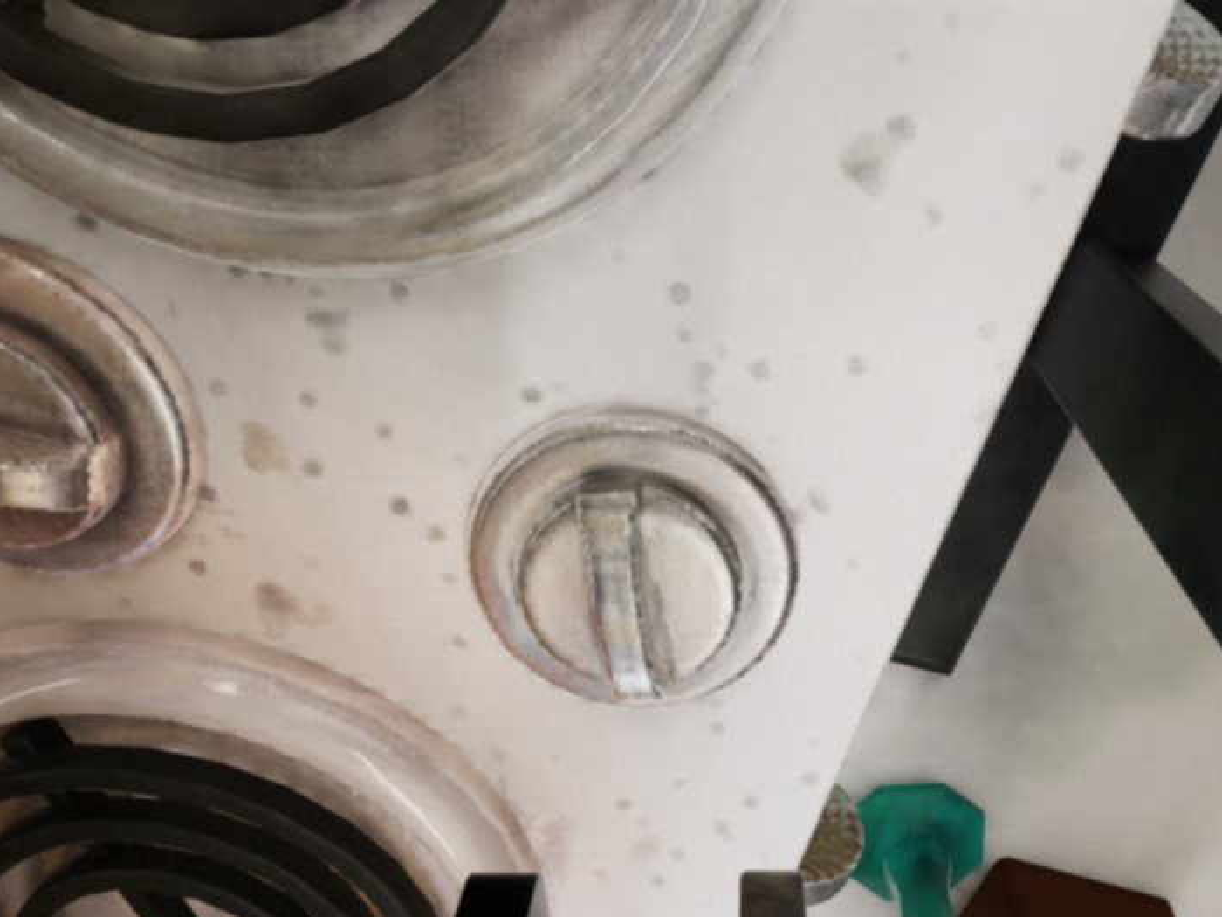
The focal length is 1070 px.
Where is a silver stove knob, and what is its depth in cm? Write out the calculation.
Position in the image: (632, 582)
Edges: (548, 499), (710, 661)
Apparent size = sqrt((710 - 548)^2 + (661 - 499)^2) = 229 px
Physical size ≈ 3.6 cm
Distance from the camera = focal length * physical size / apparent size = 1070 * 3.6 / 229 = 16.8 cm
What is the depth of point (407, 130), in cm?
13.5
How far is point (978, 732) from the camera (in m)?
0.93
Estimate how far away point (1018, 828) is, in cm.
98.4
